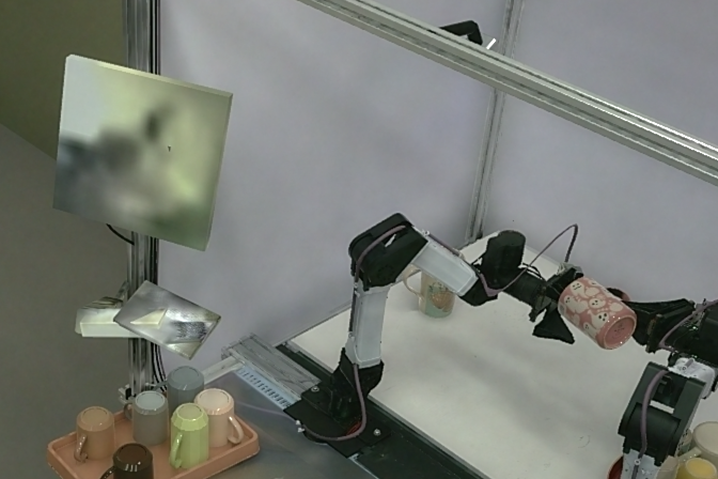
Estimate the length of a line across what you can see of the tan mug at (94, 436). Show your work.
Physical size ≈ 10.3 cm
Endpoints: (94, 406), (94, 460)
Size in pixels = 460 - 406 = 54 px
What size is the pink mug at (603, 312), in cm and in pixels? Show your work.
Physical size ≈ 14.1 cm
Endpoints: (570, 284), (631, 335)
Size in pixels = √((631 - 570)² + (335 - 284)²) = 80 px
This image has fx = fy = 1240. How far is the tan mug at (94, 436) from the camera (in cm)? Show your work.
Depth = focal length × physical size / size in pixels = 1240 × 10.3 / 54 = 236.5 cm
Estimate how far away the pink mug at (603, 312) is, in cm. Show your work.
Depth = focal length × physical size / size in pixels = 1240 × 14.1 / 80 = 218.6 cm
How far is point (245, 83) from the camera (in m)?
2.33
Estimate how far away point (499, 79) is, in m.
1.51
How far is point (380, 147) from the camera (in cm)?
271.1
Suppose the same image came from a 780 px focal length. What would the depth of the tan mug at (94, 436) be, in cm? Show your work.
Depth = focal length × physical size / size in pixels = 780 × 10.3 / 54 = 148.8 cm
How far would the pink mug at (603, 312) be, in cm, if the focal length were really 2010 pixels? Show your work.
Depth = focal length × physical size / size in pixels = 2010 × 14.1 / 80 = 354.3 cm
